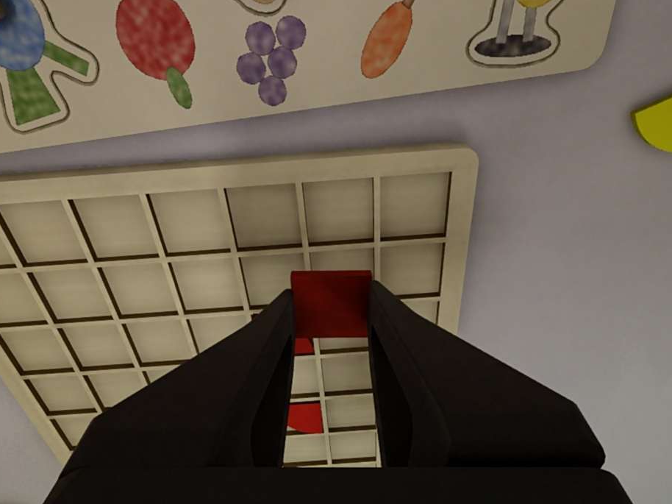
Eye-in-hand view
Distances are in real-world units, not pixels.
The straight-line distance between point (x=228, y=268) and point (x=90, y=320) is 6.6 centimetres.
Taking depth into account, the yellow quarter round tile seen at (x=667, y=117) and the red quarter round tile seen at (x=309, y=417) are 19.8 centimetres apart.
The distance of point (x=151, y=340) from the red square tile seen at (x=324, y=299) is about 10.2 centimetres.
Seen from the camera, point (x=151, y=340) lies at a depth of 18.1 centimetres.
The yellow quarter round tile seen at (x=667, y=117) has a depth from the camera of 14.4 centimetres.
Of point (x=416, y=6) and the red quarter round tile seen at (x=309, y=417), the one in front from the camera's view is point (x=416, y=6).
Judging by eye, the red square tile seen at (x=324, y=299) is 12.4 centimetres from the camera.
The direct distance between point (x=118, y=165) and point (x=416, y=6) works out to 11.5 centimetres.
